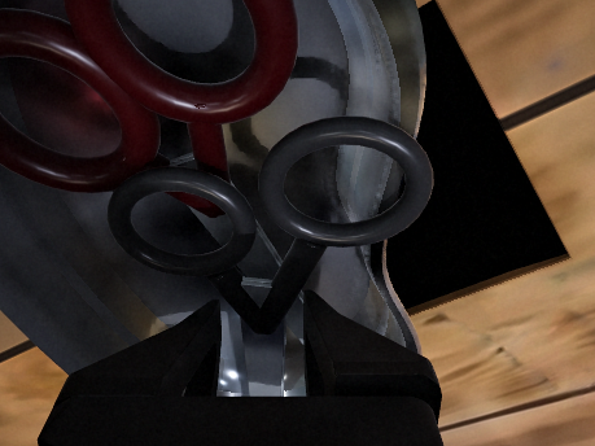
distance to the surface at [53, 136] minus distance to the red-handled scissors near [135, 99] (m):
0.037
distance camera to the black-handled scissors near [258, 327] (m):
0.169
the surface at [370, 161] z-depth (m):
0.144
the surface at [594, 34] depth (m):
0.149
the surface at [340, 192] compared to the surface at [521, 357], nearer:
surface at [340, 192]
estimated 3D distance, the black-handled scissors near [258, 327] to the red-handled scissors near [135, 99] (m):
0.074
